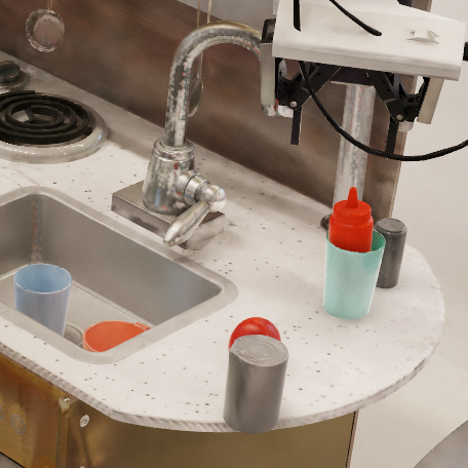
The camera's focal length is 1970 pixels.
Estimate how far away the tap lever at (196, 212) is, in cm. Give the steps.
Physical span ≈ 6.0 cm
Edge pixels: (182, 243), (211, 183)
Span in the image = √((211 - 182)² + (243 - 183)²) = 67 px
Distance from the camera = focal length · physical span / span in the image = 1970 · 6.0 / 67 = 176.4 cm
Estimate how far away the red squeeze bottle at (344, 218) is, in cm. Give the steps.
Physical span ≈ 3.5 cm
Edge pixels: (329, 217), (373, 220)
Span in the image = √((373 - 329)² + (220 - 217)²) = 44 px
Distance from the camera = focal length · physical span / span in the image = 1970 · 3.5 / 44 = 156.7 cm
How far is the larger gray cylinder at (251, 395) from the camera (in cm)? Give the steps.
Physical span ≈ 7.3 cm
Edge pixels: (246, 432), (262, 334)
Span in the image = √((262 - 246)² + (432 - 334)²) = 99 px
Distance from the camera = focal length · physical span / span in the image = 1970 · 7.3 / 99 = 145.3 cm
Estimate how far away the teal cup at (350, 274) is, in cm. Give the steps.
Physical span ≈ 4.3 cm
Edge pixels: (324, 273), (377, 275)
Span in the image = √((377 - 324)² + (275 - 273)²) = 53 px
Distance from the camera = focal length · physical span / span in the image = 1970 · 4.3 / 53 = 159.8 cm
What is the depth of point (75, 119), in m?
1.843
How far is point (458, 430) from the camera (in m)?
1.636
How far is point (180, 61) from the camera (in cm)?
164.3
